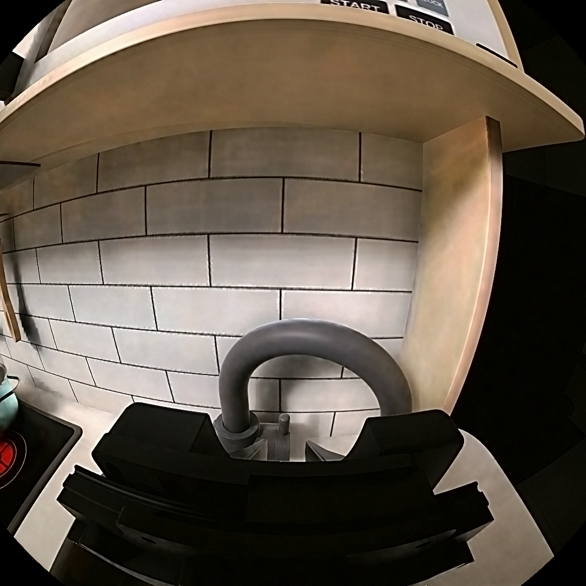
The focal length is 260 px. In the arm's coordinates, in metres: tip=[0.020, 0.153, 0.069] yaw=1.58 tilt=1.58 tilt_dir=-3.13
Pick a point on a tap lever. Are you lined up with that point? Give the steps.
Tap lever: at (284, 427)
Going straight down, the gripper lands at: (286, 489)
Gap right in the image ≈ -0.002 m
Gap up in the image ≈ 0.027 m
Image right, in the arm's axes = (cos(yaw), sin(yaw)) = (cos(1.58), sin(1.58)) = (-0.009, 1.000)
Image up, in the arm's axes = (-sin(yaw), cos(yaw)) = (-1.000, -0.009)
Move = gap right * image right + gap up * image up = -0.002 * (-0.009, 1.000) + 0.027 * (-1.000, -0.009) = (-0.027, -0.002) m
New position = tip + move = (0.020, 0.153) + (-0.027, -0.002) = (-0.007, 0.151) m
Distance to move = sqrt((-0.027)^2 + (-0.002)^2) = 0.027 m
Lined up (within 0.02 m)? 0.027 >= 0.02, so no
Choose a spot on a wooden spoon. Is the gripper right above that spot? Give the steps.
Wooden spoon: at (8, 312)
Going straight down, the gripper lands at: (286, 489)
Gap right in the image ≈ -0.300 m
Gap up in the image ≈ 0.032 m
Image right, in the arm's axes = (cos(yaw), sin(yaw)) = (cos(1.58), sin(1.58)) = (-0.009, 1.000)
Image up, in the arm's axes = (-sin(yaw), cos(yaw)) = (-1.000, -0.009)
Move = gap right * image right + gap up * image up = -0.300 * (-0.009, 1.000) + 0.032 * (-1.000, -0.009) = (-0.029, -0.300) m
New position = tip + move = (0.020, 0.153) + (-0.029, -0.300) = (-0.009, -0.147) m
Distance to move = sqrt((-0.029)^2 + (-0.300)^2) = 0.301 m
Lined up (within 0.02 m)? 0.301 >= 0.02, so no
